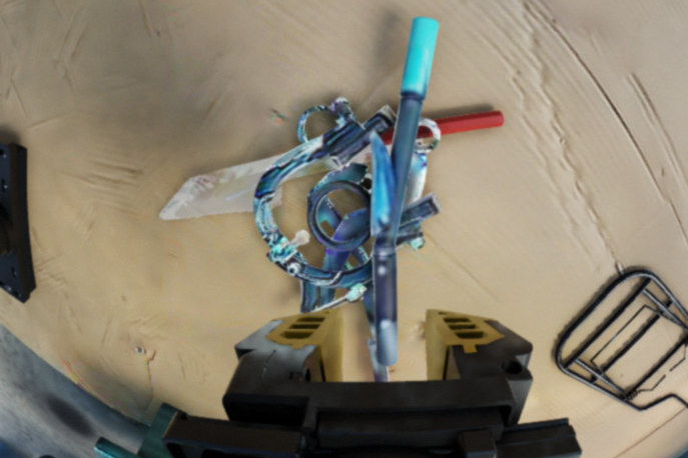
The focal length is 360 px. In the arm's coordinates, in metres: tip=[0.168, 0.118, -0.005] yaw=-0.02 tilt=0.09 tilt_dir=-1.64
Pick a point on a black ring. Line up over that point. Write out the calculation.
Black ring: at (322, 236)
Spot straight below the gripper: (384, 255)
Offset right in the image ≈ -0.040 m
Offset up in the image ≈ 0.007 m
Image right, in the arm's axes = (cos(yaw), sin(yaw)) = (cos(-0.02), sin(-0.02)) = (1.000, -0.020)
Image up, in the arm's axes = (-sin(yaw), cos(yaw)) = (0.020, 1.000)
Move = offset right × image right + offset up × image up = -0.040 × (1.000, -0.020) + 0.007 × (0.020, 1.000) = (-0.040, 0.008) m
Target = tip + move = (0.168, 0.118) + (-0.040, 0.008) = (0.128, 0.126) m
Length of the move = √((-0.040)² + 0.008²) = 0.041 m
Already lined up (within 0.02 m)? 0.041 ≥ 0.02, so no
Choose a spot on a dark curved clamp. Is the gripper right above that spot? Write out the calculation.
Dark curved clamp: at (333, 142)
Spot straight below the gripper: (384, 255)
Offset right in the image ≈ -0.031 m
Offset up in the image ≈ 0.068 m
Image right, in the arm's axes = (cos(yaw), sin(yaw)) = (cos(-0.02), sin(-0.02)) = (1.000, -0.020)
Image up, in the arm's axes = (-sin(yaw), cos(yaw)) = (0.020, 1.000)
Move = offset right × image right + offset up × image up = -0.031 × (1.000, -0.020) + 0.068 × (0.020, 1.000) = (-0.030, 0.069) m
Target = tip + move = (0.168, 0.118) + (-0.030, 0.069) = (0.138, 0.187) m
Length of the move = √((-0.030)² + 0.069²) = 0.075 m
Lined up (within 0.02 m)? 0.075 ≥ 0.02, so no
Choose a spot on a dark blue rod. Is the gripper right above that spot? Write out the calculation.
Dark blue rod: at (426, 28)
Spot straight below the gripper: (384, 255)
Offset right in the image ≈ 0.022 m
Offset up in the image ≈ 0.137 m
Image right, in the arm's axes = (cos(yaw), sin(yaw)) = (cos(-0.02), sin(-0.02)) = (1.000, -0.020)
Image up, in the arm's axes = (-sin(yaw), cos(yaw)) = (0.020, 1.000)
Move = offset right × image right + offset up × image up = 0.022 × (1.000, -0.020) + 0.137 × (0.020, 1.000) = (0.025, 0.137) m
Target = tip + move = (0.168, 0.118) + (0.025, 0.137) = (0.193, 0.255) m
Length of the move = √(0.025² + 0.137²) = 0.139 m
Lined up (within 0.02 m)? 0.139 ≥ 0.02, so no
